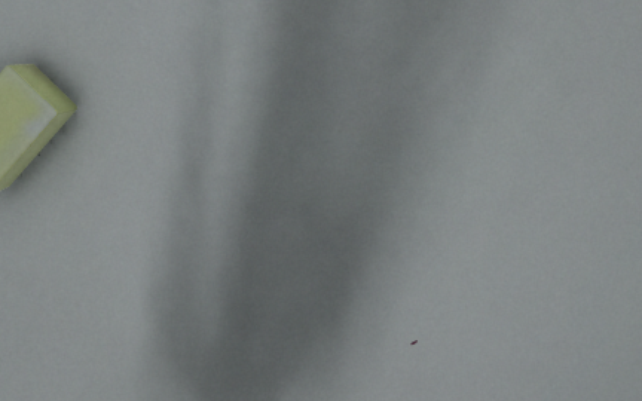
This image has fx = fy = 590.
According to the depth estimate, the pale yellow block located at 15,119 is 175 mm from the camera.
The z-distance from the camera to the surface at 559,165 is 207 mm.
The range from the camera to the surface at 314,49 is 193 mm.
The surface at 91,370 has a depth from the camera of 217 mm.
